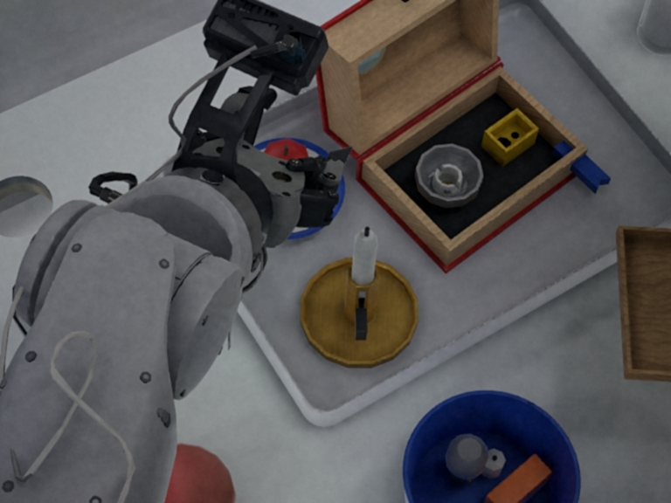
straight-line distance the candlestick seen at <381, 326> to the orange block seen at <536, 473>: 6.8 in
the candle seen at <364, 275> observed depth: 36.6 in
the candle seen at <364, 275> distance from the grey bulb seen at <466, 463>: 6.1 in
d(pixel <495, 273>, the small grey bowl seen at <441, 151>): 4.5 in
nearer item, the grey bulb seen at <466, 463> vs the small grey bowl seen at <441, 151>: the grey bulb
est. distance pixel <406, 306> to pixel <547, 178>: 6.3 in
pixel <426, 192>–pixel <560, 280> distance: 5.1 in
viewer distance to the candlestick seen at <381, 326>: 39.3 in
